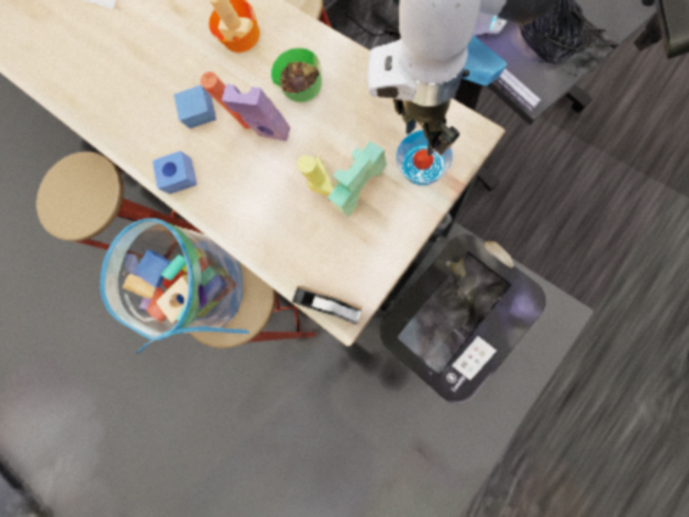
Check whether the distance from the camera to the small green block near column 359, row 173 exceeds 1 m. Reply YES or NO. NO
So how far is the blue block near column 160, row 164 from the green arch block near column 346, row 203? About 0.473 m
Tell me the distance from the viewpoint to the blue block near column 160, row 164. About 0.826 m
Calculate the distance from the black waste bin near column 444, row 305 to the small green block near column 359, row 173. About 0.669 m
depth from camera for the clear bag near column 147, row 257 About 0.988 m
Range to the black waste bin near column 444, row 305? About 1.120 m
